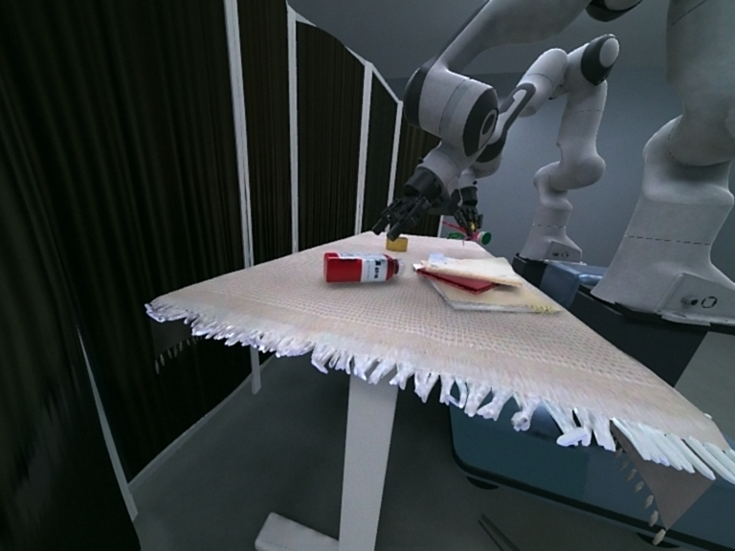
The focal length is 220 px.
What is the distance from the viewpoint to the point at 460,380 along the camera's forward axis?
9.24 inches

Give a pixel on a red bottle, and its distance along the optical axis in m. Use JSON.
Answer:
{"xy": [346, 271], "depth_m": 0.471}

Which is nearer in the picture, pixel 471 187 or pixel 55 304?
pixel 55 304

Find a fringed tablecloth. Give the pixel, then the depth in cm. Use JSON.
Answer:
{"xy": [593, 374], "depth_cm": 25.7}

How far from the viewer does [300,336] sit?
0.290 metres

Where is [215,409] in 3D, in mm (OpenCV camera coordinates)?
(-581, 515, 845)

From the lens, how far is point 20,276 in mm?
254

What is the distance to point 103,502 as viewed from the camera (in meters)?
0.397

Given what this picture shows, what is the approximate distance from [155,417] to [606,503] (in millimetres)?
1279

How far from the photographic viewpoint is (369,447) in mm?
394

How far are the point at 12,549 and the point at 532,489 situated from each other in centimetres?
100.4

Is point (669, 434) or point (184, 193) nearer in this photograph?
point (669, 434)

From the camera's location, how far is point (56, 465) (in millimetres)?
306

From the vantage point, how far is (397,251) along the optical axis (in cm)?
88.7

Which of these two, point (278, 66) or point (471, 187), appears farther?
point (278, 66)

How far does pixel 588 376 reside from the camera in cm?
25.3

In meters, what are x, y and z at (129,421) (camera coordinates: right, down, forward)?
(-0.638, 0.392, 0.592)

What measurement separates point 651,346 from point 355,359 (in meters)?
0.619

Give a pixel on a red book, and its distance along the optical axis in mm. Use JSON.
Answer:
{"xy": [482, 288], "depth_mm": 470}

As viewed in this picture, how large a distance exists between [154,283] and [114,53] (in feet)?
1.655

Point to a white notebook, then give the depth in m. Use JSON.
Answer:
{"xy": [460, 268], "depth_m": 0.562}
